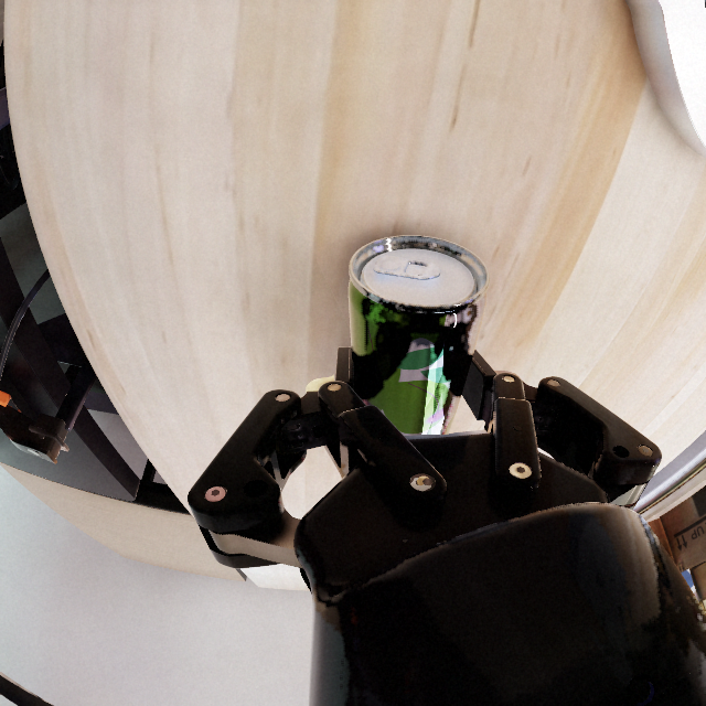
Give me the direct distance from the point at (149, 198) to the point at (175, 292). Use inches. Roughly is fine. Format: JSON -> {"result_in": 2}
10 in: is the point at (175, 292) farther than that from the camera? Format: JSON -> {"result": false}
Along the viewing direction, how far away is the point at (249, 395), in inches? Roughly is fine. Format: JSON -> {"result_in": 9}
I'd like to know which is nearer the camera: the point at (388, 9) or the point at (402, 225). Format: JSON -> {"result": "point at (388, 9)"}
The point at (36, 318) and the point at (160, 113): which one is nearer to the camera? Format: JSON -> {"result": "point at (160, 113)"}
